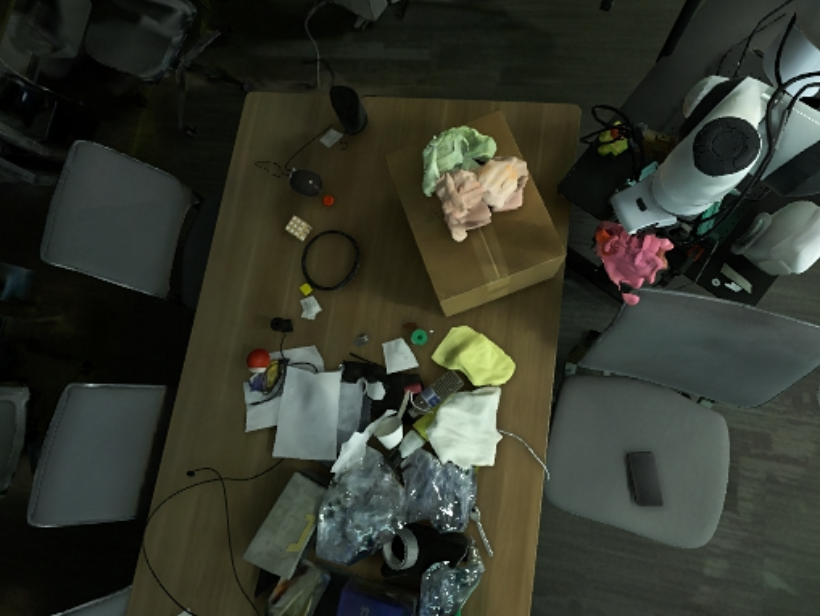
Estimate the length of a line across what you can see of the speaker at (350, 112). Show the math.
Real size ≈ 17.9 cm
Edge pixels: (337, 85), (360, 132)
Size in the image = √((360 − 337)² + (132 − 85)²) = 52 px
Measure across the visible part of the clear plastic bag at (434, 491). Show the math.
Real size ≈ 21.3 cm
Edge pixels: (404, 483), (475, 503)
Size in the image = √((475 − 404)² + (503 − 483)²) = 74 px
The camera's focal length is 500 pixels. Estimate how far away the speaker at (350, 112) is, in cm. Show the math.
Depth = focal length × real size / size in the image = 500 × 17.9 / 52 = 172.1 cm
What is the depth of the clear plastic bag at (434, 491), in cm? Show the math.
Depth = focal length × real size / size in the image = 500 × 21.3 / 74 = 143.9 cm
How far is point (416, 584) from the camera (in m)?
1.431
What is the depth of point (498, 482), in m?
1.444
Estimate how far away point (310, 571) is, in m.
1.422
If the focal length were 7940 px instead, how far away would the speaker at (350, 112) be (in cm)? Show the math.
Depth = focal length × real size / size in the image = 7940 × 17.9 / 52 = 2733.2 cm
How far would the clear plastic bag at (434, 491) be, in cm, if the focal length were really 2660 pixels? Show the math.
Depth = focal length × real size / size in the image = 2660 × 21.3 / 74 = 765.6 cm
